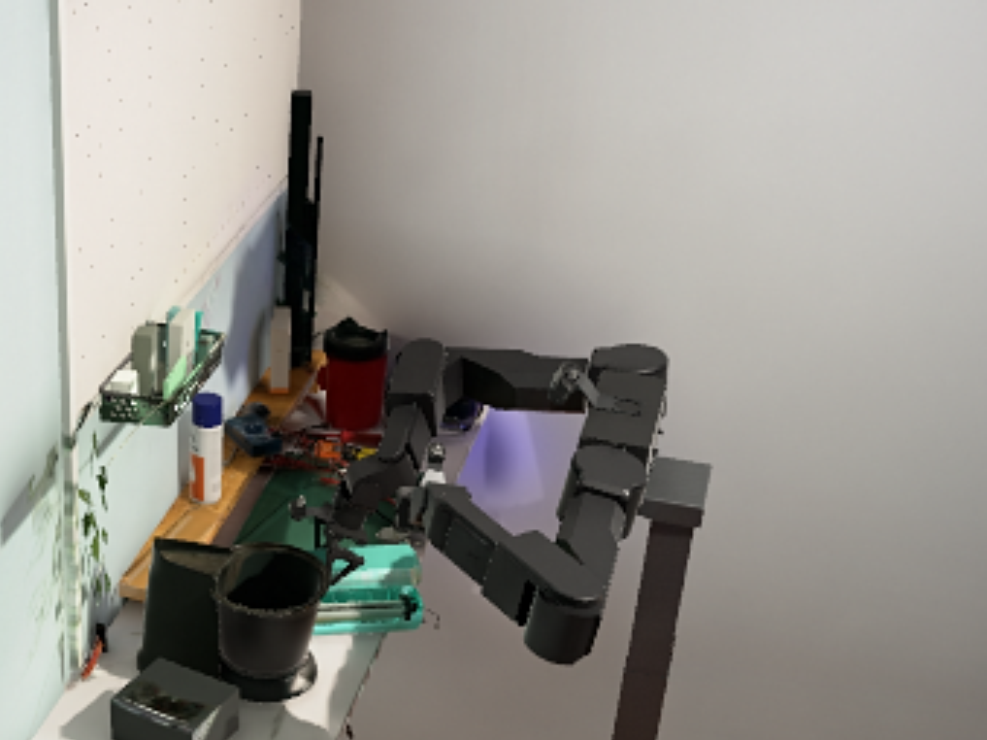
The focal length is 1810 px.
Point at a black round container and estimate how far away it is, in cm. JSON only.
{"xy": [275, 575], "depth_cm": 299.3}
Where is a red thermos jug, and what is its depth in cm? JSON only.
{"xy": [350, 371], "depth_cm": 365.5}
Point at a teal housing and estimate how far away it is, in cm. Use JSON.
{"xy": [400, 566], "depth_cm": 310.6}
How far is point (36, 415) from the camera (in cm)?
259.0
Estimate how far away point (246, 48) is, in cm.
323.2
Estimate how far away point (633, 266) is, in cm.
362.1
